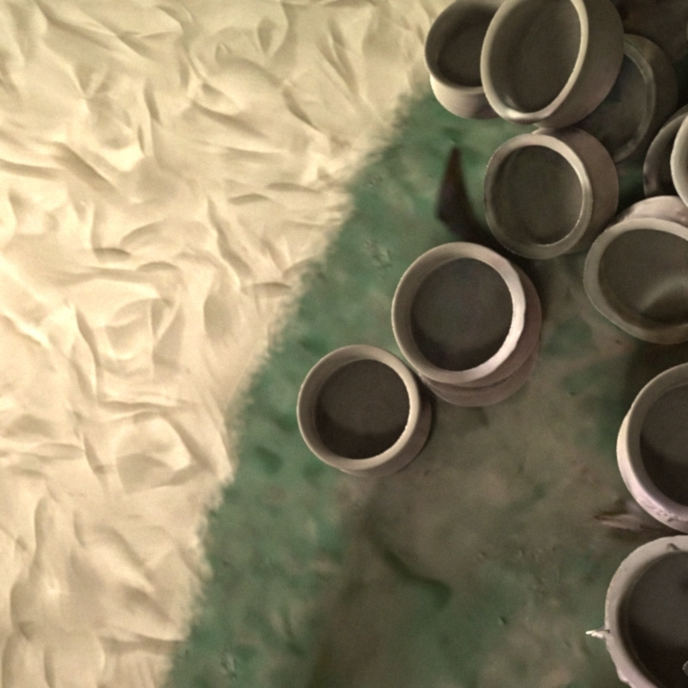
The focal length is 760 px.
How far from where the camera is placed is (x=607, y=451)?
102.9cm

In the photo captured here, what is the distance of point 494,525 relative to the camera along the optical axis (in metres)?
1.052

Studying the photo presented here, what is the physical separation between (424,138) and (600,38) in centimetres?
35.7

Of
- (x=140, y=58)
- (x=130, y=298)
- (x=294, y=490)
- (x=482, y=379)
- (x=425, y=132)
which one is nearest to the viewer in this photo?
(x=482, y=379)

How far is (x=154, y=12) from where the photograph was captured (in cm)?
151.3

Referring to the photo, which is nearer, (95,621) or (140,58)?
(95,621)

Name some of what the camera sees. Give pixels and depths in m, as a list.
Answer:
- grey pot [528, 211]: 1.147 m

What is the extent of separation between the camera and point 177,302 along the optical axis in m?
1.315

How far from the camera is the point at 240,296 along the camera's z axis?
1278 mm

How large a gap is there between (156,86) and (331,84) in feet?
1.198

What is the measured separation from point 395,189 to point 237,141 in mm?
322

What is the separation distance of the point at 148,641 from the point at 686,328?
2.950ft

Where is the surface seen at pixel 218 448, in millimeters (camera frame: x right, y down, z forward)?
(-201, 167, 1216)

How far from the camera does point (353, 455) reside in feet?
3.674

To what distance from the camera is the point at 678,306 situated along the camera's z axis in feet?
3.396

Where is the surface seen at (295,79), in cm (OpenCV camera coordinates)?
(-8.6, -47.3, 135.9)

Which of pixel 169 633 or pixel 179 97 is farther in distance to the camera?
pixel 179 97

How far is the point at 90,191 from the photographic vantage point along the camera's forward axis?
144.3 cm
